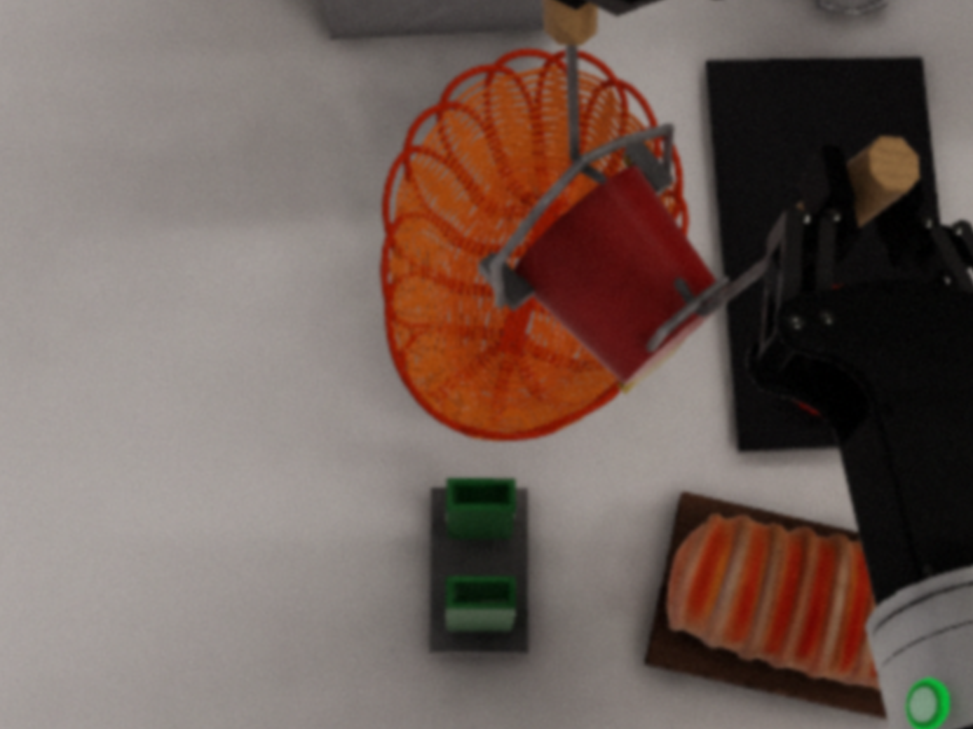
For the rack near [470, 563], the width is 43 mm.
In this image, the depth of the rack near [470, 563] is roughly 775 mm.
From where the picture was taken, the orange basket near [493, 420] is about 770 mm away.
